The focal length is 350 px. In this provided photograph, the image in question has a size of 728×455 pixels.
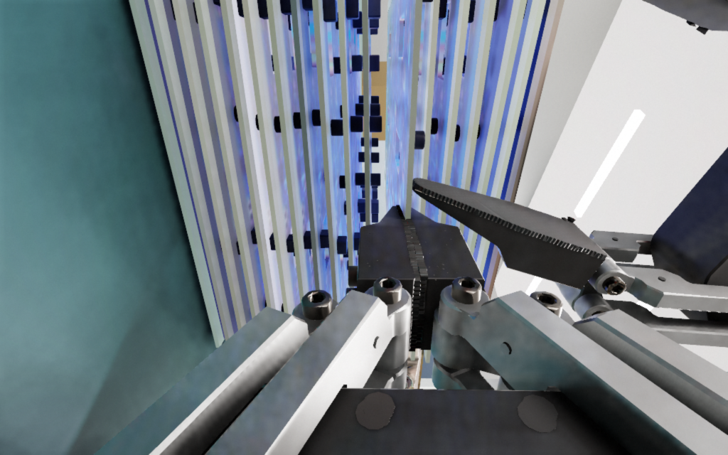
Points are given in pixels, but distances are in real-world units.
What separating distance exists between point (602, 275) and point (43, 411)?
14.6cm

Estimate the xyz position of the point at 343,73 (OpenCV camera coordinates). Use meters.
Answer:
(-0.006, -0.047, 0.108)

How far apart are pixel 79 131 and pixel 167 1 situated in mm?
50

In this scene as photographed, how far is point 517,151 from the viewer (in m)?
0.124

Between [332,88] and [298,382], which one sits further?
[332,88]

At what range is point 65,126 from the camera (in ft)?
0.276

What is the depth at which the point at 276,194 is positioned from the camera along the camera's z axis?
0.128m

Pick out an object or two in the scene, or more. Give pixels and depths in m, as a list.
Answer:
- circuit board panel (410, 13): 0.093 m

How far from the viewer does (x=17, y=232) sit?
0.238ft

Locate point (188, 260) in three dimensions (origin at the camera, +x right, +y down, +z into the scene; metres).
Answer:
(-0.070, 0.013, 0.140)

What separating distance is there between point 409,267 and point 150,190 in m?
0.091

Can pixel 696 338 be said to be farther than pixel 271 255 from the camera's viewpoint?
No

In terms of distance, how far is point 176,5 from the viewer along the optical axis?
0.332ft

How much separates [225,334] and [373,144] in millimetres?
140

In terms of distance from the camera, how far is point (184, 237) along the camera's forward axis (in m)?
0.137

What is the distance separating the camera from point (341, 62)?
10.6 centimetres

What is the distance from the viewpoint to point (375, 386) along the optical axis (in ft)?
0.223

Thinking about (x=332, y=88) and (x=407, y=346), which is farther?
(x=332, y=88)
